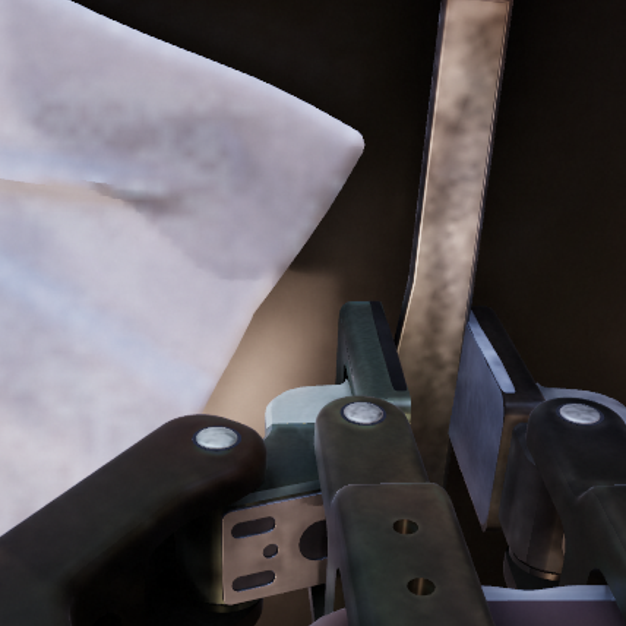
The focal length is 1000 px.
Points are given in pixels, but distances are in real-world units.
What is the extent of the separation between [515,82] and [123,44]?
6.1 centimetres

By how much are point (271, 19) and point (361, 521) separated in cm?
8.8

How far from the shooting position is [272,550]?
12.1 cm

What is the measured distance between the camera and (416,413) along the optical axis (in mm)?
169

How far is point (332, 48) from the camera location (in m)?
0.158

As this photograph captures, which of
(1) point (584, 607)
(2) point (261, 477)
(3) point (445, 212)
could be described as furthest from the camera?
(3) point (445, 212)

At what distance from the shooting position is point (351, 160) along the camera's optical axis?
5.83 inches

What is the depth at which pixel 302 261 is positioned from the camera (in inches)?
6.76

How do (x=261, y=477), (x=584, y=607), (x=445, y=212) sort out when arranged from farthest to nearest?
(x=445, y=212) > (x=261, y=477) > (x=584, y=607)

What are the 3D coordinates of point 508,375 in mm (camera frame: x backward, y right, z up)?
(-143, 27, -9)

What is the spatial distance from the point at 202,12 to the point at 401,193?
0.042 meters

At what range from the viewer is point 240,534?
11.8cm

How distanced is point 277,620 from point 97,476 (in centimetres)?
10.6

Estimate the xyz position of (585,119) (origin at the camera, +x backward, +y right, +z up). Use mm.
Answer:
(-165, 43, 30)

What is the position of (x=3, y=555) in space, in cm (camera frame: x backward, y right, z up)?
(-9.6, -3.0, -2.4)

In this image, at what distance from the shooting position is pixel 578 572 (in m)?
0.107

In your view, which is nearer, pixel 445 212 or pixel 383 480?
pixel 383 480

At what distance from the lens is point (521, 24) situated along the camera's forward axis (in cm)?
15.8

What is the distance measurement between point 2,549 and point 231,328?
78 millimetres

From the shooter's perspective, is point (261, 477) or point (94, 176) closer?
point (261, 477)

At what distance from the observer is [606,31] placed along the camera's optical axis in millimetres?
159

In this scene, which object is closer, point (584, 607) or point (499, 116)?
point (584, 607)

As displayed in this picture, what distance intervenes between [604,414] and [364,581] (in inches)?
2.06
